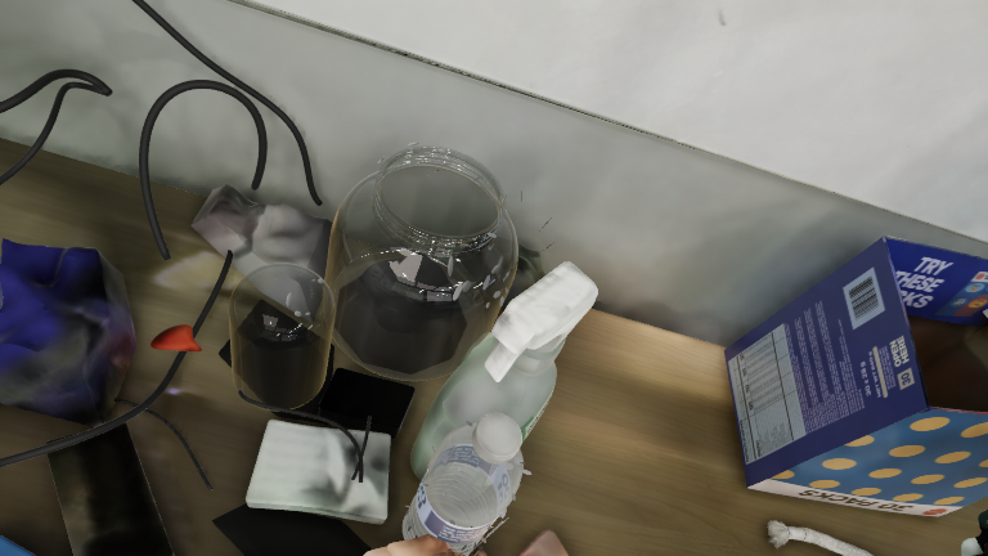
the white rounded slab at column 292, row 474 camera depth: 534 millimetres
longest extent of the white rounded slab at column 292, row 474: 109 millimetres
the white rounded slab at column 292, row 474 width: 70 millimetres
closer to viewer the clear container at column 278, row 358 vs the clear water bottle at column 492, row 462: the clear water bottle
